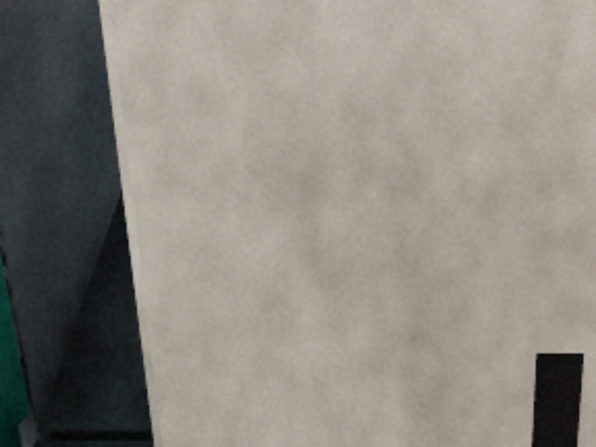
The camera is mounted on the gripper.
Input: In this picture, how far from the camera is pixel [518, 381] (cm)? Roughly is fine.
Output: Relative to the camera, pixel [518, 381] sits at a depth of 13 cm.
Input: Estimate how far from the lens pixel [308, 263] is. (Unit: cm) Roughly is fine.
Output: Seen from the camera, pixel [308, 263] lies at a depth of 12 cm.
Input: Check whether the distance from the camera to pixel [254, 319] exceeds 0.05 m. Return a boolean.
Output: true
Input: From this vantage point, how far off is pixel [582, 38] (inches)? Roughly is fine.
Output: From the viewpoint of this photo, pixel [582, 38] is 4 in away.
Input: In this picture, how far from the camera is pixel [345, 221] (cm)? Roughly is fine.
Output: Pixel [345, 221] sits 12 cm from the camera.
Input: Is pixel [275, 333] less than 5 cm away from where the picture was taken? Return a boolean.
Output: false
